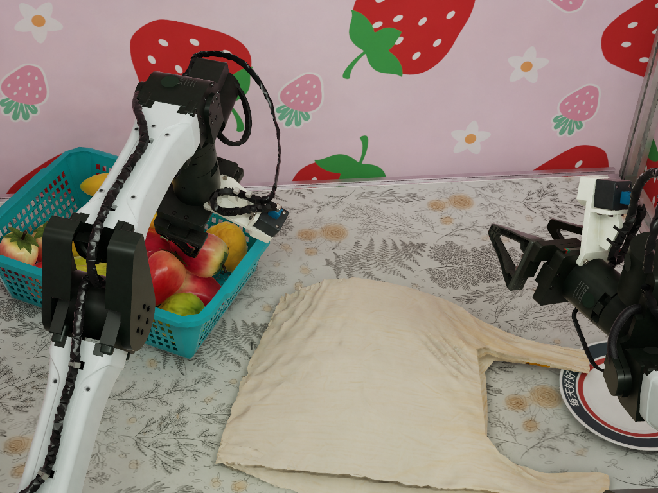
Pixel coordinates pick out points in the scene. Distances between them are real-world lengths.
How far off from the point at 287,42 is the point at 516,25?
34.1cm

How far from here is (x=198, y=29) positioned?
1.506 meters

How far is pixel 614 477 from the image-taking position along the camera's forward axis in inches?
49.16

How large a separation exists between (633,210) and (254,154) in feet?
2.423

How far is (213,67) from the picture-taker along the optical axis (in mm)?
1206

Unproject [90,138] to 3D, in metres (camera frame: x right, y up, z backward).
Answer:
(-0.359, 0.162, -1.594)

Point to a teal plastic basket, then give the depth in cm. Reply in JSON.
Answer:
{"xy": [77, 169], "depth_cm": 153.0}

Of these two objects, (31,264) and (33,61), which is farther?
(33,61)

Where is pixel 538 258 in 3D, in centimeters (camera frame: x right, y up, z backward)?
(21.5, -1.2, -108.6)

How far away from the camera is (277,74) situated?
1.569m

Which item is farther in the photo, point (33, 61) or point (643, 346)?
point (33, 61)

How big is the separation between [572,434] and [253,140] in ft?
2.189

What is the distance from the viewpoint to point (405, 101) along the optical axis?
1629 mm

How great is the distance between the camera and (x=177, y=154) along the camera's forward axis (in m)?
1.078

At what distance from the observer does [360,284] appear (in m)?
1.413

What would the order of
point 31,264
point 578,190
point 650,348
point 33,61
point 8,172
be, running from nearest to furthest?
point 650,348
point 578,190
point 31,264
point 33,61
point 8,172

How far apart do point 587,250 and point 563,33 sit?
1.976 feet

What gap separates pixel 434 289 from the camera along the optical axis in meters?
1.487
